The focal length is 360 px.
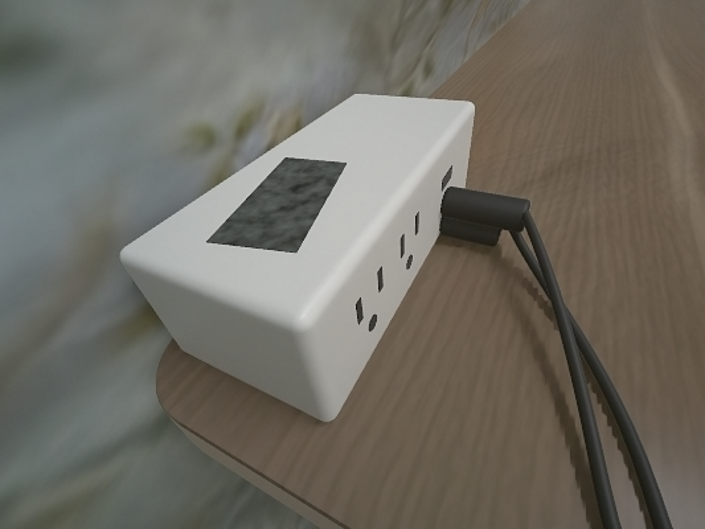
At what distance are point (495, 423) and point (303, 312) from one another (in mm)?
63

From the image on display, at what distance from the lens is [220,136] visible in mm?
124

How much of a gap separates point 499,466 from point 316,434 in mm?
47

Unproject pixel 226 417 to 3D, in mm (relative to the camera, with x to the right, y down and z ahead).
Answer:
(-36, 44, 104)

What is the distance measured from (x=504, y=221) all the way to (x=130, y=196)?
0.405 ft

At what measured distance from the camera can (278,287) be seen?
7.7 centimetres

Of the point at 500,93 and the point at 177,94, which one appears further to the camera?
the point at 500,93

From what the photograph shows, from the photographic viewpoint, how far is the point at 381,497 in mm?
85

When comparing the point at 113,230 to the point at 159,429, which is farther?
the point at 159,429

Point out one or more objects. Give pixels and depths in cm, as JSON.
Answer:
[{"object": "white power strip", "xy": [307, 299], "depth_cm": 7.4}]

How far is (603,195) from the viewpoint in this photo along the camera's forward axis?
0.17 metres

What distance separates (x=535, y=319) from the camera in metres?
0.12

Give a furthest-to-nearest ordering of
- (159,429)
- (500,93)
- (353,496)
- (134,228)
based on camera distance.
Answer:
(500,93)
(159,429)
(134,228)
(353,496)

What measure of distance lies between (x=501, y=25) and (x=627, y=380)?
22.11 inches

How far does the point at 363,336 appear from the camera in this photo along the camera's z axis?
0.330 feet

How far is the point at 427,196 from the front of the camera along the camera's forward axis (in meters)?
0.12

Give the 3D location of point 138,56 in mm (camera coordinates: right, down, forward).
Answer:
(-54, -52, 91)

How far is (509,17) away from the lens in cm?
53.8
